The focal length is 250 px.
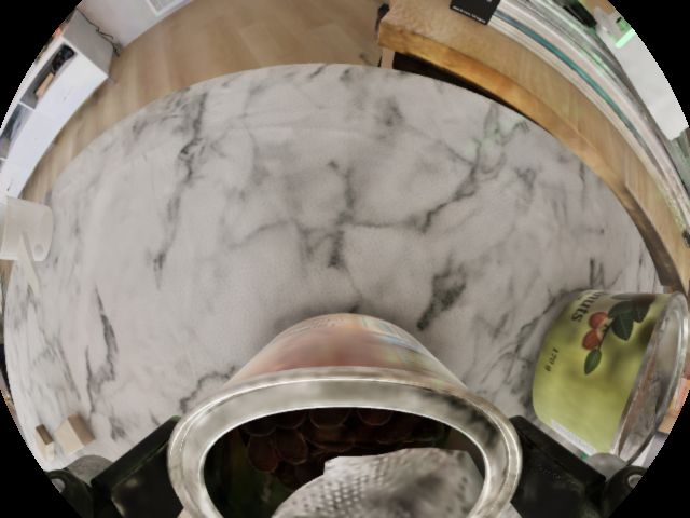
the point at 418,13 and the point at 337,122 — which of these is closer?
the point at 337,122

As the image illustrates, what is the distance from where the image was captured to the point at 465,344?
0.098 m

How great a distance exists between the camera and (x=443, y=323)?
0.098 metres

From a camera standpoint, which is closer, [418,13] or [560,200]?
[560,200]

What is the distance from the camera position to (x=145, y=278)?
0.099m

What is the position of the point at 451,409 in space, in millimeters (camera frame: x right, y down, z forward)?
(19, 27, 38)

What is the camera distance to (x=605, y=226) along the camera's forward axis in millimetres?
101

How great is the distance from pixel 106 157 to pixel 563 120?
1.117 feet

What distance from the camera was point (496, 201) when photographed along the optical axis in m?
0.101

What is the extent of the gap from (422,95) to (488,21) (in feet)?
0.530

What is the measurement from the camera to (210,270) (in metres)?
0.099

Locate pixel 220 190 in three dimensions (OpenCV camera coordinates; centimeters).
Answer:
(-5.5, -3.0, 10.1)

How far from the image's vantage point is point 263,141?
0.102m

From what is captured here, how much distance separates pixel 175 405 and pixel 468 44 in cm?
31.1

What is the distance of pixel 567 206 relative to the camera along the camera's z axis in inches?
3.97

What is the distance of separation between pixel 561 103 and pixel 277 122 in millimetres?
232

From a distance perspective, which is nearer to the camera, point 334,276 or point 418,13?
point 334,276
